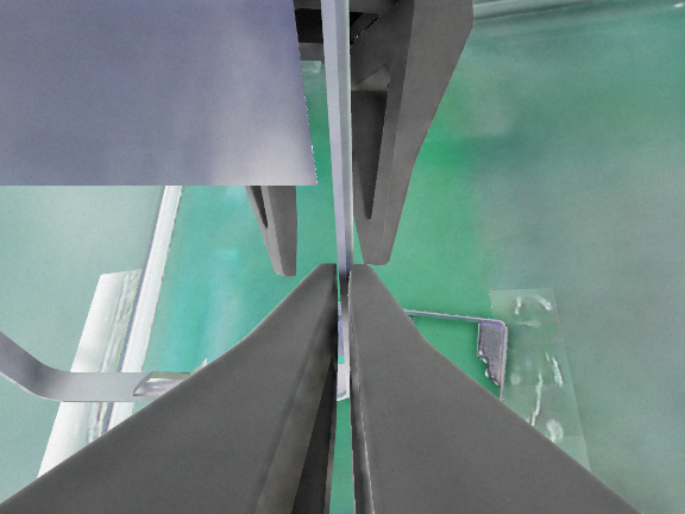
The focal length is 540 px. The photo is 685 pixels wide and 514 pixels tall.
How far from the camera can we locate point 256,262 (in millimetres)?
499

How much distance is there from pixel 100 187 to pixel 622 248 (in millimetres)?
524

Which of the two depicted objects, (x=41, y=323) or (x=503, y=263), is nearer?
(x=503, y=263)

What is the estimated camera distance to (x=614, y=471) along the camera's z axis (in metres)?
0.35

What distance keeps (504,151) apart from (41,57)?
499 mm

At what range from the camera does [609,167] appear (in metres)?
0.48

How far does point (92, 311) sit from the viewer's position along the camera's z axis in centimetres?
50.8

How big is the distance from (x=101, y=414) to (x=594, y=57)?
57.9cm

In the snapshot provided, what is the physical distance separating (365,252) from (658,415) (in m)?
0.30

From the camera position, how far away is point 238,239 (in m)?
0.52

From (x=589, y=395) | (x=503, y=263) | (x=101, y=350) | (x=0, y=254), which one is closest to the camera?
(x=589, y=395)

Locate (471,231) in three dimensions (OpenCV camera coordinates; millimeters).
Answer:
(114, -23, 470)

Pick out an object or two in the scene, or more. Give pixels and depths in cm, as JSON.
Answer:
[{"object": "metal rail", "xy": [142, 313], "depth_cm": 49.4}]

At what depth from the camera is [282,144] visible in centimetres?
6.4

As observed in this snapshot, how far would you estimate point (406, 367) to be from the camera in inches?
1.86

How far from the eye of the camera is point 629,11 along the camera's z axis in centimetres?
57.6

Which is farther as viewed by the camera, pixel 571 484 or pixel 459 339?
pixel 459 339

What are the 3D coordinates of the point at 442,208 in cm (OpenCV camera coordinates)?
(9.2, -4.4, 48.9)
